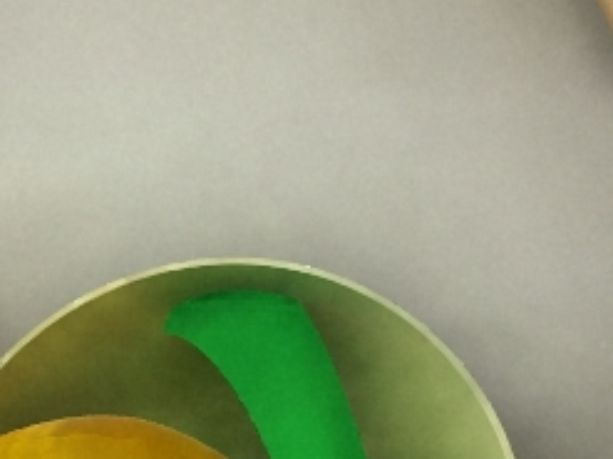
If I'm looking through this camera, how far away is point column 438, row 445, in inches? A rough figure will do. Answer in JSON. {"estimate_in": 8}
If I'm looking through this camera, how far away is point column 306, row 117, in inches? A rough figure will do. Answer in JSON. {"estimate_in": 10}
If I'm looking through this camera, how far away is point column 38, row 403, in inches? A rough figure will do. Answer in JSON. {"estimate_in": 8}
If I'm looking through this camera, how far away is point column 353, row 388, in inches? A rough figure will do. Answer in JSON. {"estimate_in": 8}
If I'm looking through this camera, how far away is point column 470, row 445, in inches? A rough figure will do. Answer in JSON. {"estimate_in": 8}
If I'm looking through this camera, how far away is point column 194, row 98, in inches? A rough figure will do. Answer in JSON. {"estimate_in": 10}
